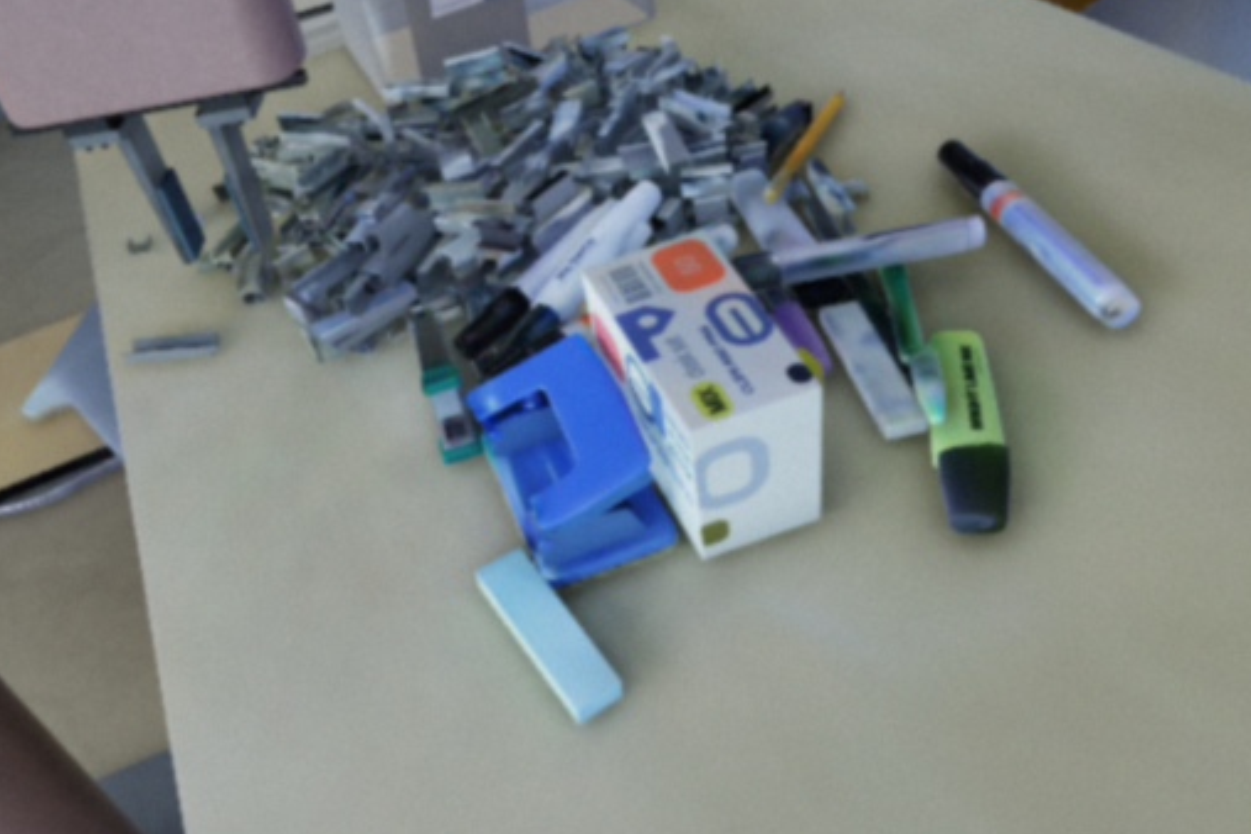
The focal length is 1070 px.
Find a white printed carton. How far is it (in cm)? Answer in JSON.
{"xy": [736, 376], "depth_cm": 36.3}
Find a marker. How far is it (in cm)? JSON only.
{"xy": [1089, 280], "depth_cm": 44.4}
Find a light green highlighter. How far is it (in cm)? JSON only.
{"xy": [978, 423], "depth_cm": 39.8}
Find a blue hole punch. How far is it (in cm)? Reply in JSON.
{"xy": [544, 435], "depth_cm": 44.6}
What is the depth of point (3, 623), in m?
1.541
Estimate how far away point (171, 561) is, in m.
0.454
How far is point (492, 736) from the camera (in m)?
0.362
